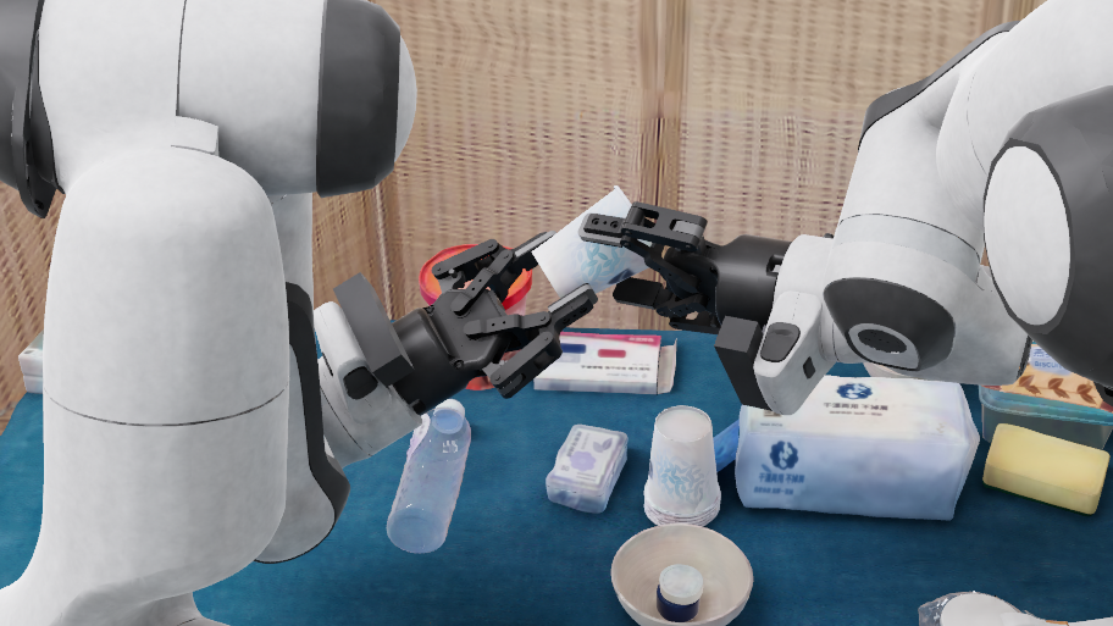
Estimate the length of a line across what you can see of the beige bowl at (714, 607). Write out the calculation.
Actual span ≈ 12.0 cm
Edge pixels: (612, 581), (752, 581)
Apparent span = 752 − 612 = 140 px
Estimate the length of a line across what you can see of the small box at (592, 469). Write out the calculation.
Actual span ≈ 6.3 cm
Edge pixels: (557, 454), (617, 480)
Apparent span = √((617 − 557)² + (480 − 454)²) = 65 px
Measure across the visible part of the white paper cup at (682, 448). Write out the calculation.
Actual span ≈ 10.4 cm
Edge pixels: (682, 405), (682, 517)
Apparent span = 517 − 405 = 112 px
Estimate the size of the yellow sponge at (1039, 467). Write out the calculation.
Actual span ≈ 10.9 cm
Edge pixels: (988, 453), (1103, 486)
Apparent span = √((1103 − 988)² + (486 − 453)²) = 120 px
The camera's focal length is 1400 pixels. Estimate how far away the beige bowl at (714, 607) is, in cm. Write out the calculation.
Depth = focal length × actual span / apparent span = 1400 × 12.0 / 140 = 120.0 cm
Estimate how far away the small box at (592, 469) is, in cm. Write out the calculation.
Depth = focal length × actual span / apparent span = 1400 × 6.3 / 65 = 135.7 cm
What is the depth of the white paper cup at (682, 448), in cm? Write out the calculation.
Depth = focal length × actual span / apparent span = 1400 × 10.4 / 112 = 130.0 cm
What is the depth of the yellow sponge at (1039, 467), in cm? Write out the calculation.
Depth = focal length × actual span / apparent span = 1400 × 10.9 / 120 = 127.2 cm
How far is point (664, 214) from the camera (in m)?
1.025
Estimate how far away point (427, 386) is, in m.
1.084
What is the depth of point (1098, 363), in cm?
50.2
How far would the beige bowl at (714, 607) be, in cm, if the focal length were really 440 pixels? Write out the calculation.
Depth = focal length × actual span / apparent span = 440 × 12.0 / 140 = 37.7 cm
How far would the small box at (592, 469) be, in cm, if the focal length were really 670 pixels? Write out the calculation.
Depth = focal length × actual span / apparent span = 670 × 6.3 / 65 = 64.9 cm
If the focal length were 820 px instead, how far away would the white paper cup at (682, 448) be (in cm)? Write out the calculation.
Depth = focal length × actual span / apparent span = 820 × 10.4 / 112 = 76.1 cm
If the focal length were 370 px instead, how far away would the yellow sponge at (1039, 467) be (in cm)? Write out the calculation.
Depth = focal length × actual span / apparent span = 370 × 10.9 / 120 = 33.6 cm
